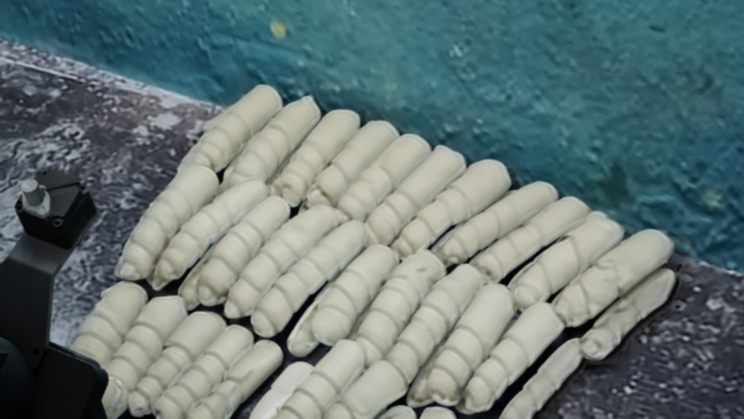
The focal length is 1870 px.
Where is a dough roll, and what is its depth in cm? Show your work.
Position in the image: (268, 148)
Endpoints: (257, 133), (285, 158)
Size in pixels = √((285 − 257)² + (158 − 133)²) = 38 px
Actual size ≈ 2.3 cm
Depth = focal length × actual size / size in pixels = 1870 × 2.3 / 38 = 113.2 cm
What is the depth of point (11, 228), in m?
1.146
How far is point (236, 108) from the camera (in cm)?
118.0
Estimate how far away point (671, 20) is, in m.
1.028
